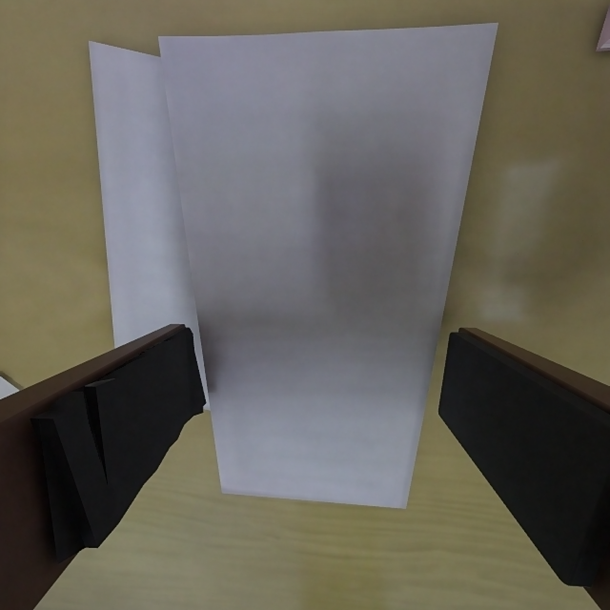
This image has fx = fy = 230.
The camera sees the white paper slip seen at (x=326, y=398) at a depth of 7.3 centimeters.
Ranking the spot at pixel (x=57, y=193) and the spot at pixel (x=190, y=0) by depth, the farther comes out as the spot at pixel (x=57, y=193).
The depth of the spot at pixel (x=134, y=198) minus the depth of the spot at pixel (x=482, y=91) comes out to 3.9 centimeters.
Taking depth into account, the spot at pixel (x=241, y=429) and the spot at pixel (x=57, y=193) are 11.7 centimeters apart.
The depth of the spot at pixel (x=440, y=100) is 4.9 centimeters.
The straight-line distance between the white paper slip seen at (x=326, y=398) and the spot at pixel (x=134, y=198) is 10.1 centimeters.
